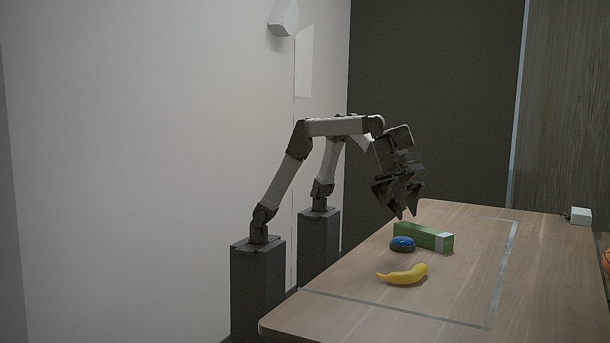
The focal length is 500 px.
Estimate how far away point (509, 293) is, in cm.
132.7
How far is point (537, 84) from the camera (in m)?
3.12
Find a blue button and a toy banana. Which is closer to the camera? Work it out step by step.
Blue button: at (404, 243), depth ≈ 163.1 cm
Toy banana: at (413, 272), depth ≈ 137.4 cm
Comparison: 137.4 < 163.1
Closer to the camera: toy banana
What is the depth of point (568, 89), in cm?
292.6
